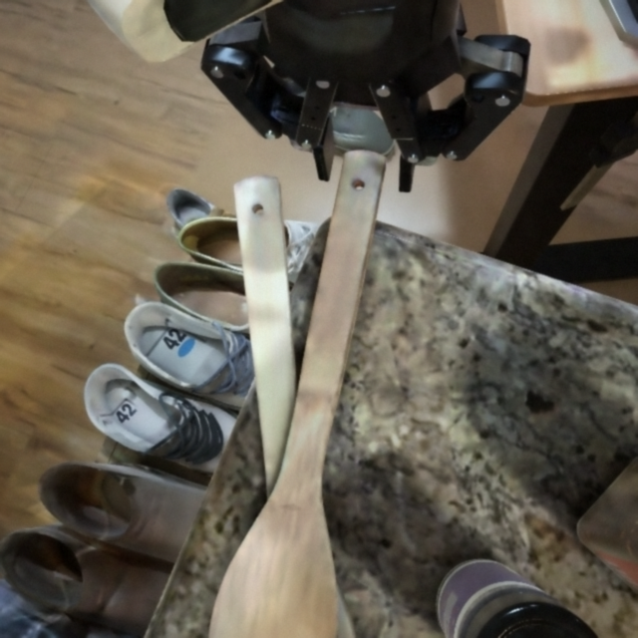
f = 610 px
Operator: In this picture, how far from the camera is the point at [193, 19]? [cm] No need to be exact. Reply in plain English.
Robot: 15 centimetres.
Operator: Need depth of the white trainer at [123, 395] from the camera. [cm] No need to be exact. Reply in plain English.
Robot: About 74 centimetres.
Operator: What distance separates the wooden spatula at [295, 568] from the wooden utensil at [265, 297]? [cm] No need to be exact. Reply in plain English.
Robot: My estimate is 14 centimetres.
